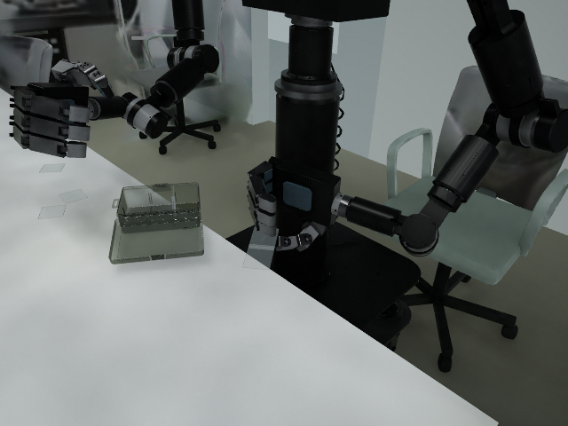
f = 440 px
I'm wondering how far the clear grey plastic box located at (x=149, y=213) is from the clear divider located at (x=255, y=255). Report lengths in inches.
9.5 in
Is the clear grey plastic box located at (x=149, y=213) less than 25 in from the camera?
nope
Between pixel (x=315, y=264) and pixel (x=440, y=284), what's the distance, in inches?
26.0 in
